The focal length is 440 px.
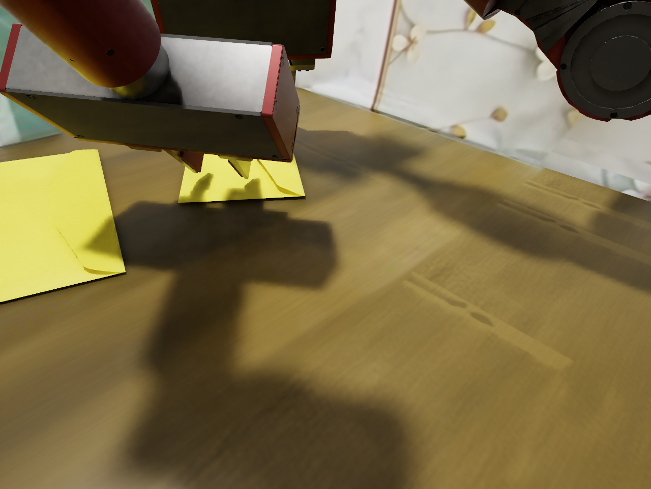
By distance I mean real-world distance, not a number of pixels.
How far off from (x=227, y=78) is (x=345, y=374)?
0.17m

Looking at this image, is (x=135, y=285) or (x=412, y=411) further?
(x=135, y=285)

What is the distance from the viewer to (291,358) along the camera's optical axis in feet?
0.81

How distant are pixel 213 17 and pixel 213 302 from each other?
263mm

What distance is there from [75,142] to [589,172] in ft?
1.80

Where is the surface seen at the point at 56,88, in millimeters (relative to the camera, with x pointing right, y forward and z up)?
(-150, 244, 87)

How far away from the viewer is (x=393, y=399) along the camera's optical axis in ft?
0.75

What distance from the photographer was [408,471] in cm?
19.8

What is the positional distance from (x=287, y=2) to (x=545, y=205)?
0.30 metres

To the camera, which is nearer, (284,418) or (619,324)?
(284,418)

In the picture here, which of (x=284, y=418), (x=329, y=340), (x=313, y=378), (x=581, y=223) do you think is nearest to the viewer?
(x=284, y=418)

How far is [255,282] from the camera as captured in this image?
299 mm

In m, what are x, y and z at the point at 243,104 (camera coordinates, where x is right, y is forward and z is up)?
(-0.044, 0.234, 0.075)

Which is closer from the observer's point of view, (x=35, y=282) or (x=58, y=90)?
(x=58, y=90)

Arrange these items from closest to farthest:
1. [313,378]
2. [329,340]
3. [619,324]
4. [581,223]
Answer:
[313,378]
[329,340]
[619,324]
[581,223]

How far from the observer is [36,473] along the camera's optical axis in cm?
19.0

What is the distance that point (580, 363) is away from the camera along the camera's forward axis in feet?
0.83

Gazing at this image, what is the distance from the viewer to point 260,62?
23.7 cm

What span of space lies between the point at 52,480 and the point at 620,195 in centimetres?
49.5

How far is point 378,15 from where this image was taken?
0.57m

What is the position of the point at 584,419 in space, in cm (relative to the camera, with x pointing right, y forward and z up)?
(13.2, 22.3, -8.9)

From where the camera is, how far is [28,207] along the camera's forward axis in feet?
1.16

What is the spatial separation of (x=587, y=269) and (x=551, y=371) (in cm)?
11.8
